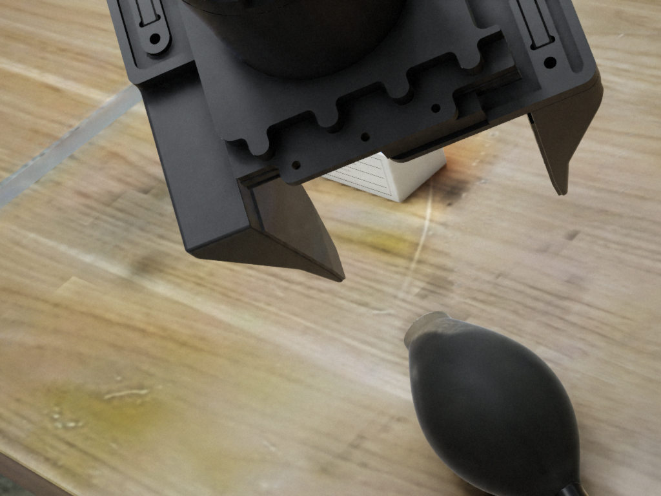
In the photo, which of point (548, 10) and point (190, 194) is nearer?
point (548, 10)

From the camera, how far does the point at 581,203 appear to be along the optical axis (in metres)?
0.698

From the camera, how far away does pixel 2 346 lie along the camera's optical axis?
73.0 centimetres

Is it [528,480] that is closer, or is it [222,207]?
[222,207]

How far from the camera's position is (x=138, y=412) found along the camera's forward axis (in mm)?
667

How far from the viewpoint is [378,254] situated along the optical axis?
70.9 centimetres

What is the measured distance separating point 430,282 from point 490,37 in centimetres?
29.7

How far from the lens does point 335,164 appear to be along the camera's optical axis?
40.3cm

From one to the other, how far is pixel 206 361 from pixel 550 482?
19.7 centimetres

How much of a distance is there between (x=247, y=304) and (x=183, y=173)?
10.78 inches

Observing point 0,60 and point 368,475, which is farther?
point 0,60

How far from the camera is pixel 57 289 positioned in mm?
754

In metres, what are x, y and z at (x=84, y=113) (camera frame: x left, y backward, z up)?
(0.141, -0.882, 0.077)

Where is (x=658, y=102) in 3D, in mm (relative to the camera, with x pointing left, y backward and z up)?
(-159, -743, 71)

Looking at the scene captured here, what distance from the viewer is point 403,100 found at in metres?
0.398

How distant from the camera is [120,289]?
74.1 cm

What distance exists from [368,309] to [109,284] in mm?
141
